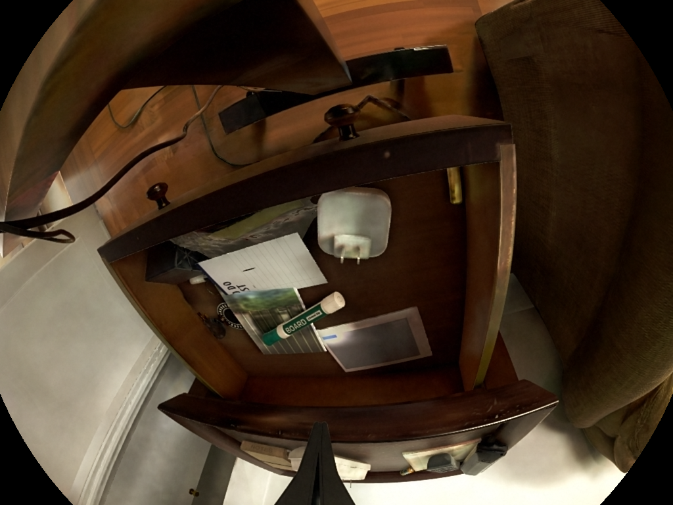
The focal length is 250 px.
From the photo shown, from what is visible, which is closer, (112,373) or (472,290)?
(472,290)

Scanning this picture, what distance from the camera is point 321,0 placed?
45.6cm

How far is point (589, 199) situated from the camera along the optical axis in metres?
0.29

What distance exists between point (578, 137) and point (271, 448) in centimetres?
76.6

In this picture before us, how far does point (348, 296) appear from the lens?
0.26 metres

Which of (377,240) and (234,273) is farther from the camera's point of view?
(234,273)

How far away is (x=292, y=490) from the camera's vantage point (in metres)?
0.06

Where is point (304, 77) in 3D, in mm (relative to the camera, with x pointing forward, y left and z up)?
(272, 42, 228)

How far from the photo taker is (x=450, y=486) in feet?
1.19

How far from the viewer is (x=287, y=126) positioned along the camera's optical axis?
0.68 m

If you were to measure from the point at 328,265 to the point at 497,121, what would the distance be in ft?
0.62

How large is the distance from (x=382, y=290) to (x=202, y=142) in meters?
0.80

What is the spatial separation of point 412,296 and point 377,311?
43 millimetres

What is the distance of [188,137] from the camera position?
28.00 inches

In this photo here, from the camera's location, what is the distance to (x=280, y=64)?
173 millimetres

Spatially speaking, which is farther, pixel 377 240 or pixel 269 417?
pixel 269 417

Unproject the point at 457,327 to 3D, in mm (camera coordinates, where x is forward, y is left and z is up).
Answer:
(273, -147, -91)
